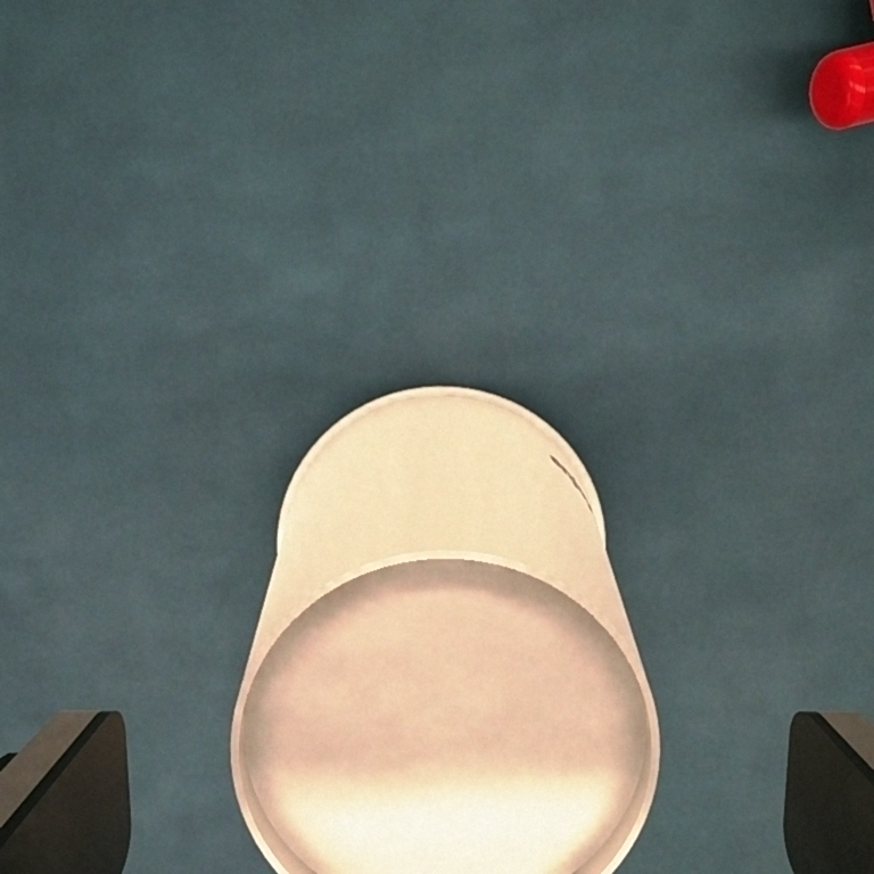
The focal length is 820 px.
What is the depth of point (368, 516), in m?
0.114
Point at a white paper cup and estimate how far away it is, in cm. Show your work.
Location: (445, 607)
Edges: (256, 630), (631, 630)
Span in pixels = 631 - 256 = 375 px
Physical span ≈ 4.6 cm
Distance = focal length * physical span / span in pixels = 820 * 4.6 / 375 = 10.1 cm
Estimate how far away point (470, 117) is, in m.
0.174
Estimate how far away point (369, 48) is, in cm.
17.1
